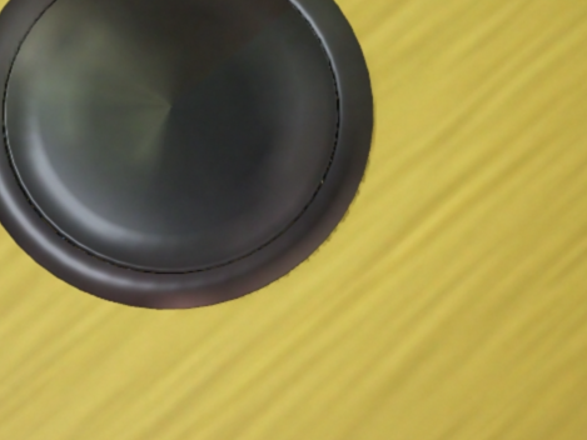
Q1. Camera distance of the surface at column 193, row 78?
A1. ~51 cm

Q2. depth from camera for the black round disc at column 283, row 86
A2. ~51 cm

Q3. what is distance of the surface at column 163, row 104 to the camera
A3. ~51 cm

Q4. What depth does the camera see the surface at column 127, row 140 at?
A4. ~51 cm

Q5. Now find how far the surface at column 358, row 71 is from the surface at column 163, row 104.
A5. ~3 cm

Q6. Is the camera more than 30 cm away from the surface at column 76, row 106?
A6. yes

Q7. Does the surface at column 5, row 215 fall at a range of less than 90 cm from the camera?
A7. yes

